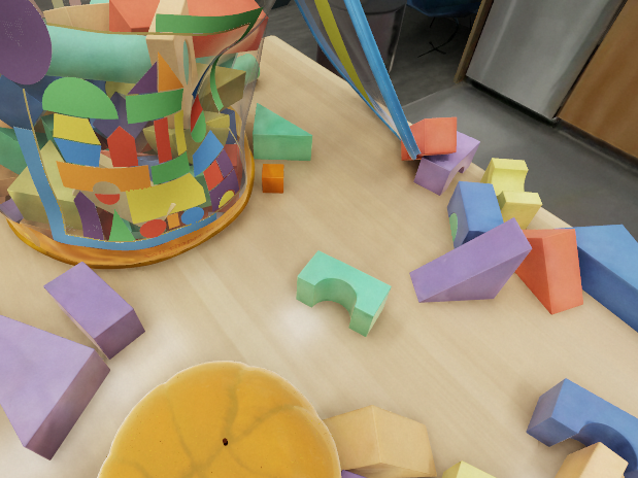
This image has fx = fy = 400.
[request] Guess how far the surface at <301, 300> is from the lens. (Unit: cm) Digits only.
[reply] 37.5
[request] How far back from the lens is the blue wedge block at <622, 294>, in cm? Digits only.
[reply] 38.8
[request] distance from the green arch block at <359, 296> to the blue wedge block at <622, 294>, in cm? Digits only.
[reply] 24.7
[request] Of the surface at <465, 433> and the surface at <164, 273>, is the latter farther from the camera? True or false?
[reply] True
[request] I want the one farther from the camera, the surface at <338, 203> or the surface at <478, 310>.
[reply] surface at <338, 203>
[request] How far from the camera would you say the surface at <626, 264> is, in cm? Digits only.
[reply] 39.5
